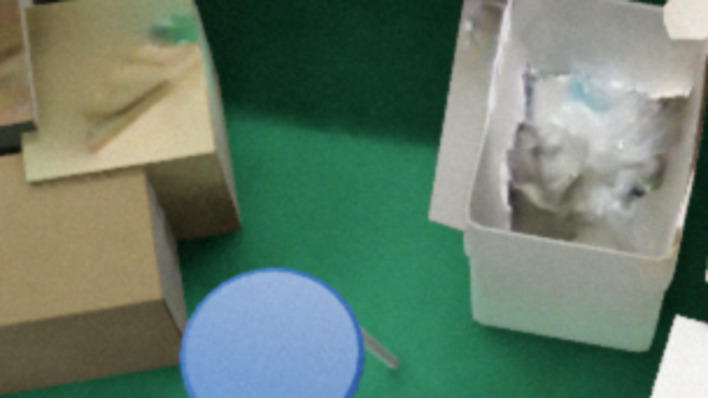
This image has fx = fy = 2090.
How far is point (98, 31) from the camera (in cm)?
362.1
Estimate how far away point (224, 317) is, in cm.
341.2
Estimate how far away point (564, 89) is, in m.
3.669
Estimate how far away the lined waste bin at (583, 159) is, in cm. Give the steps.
Real size ~ 42.3 cm
Edge pixels: (440, 143), (691, 185)
Size in the image = sqrt((691 - 440)**2 + (185 - 143)**2) = 254 px
Depth = focal length * real size / size in the image = 2090 * 42.3 / 254 = 348.1 cm
